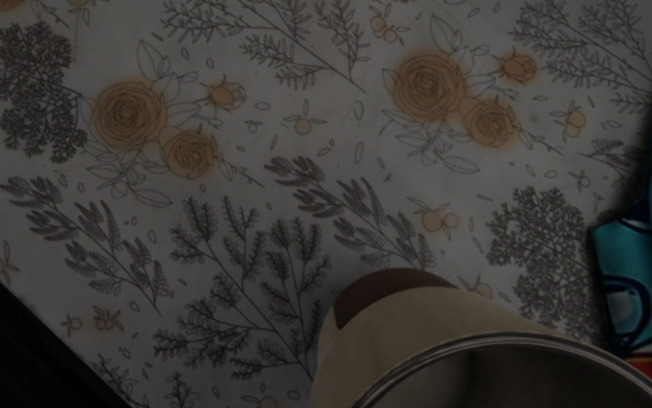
| point x=447, y=183 z distance from camera | 19.8 centimeters |
| point x=203, y=209 camera distance | 18.7 centimeters |
| point x=374, y=7 observed depth | 19.7 centimeters |
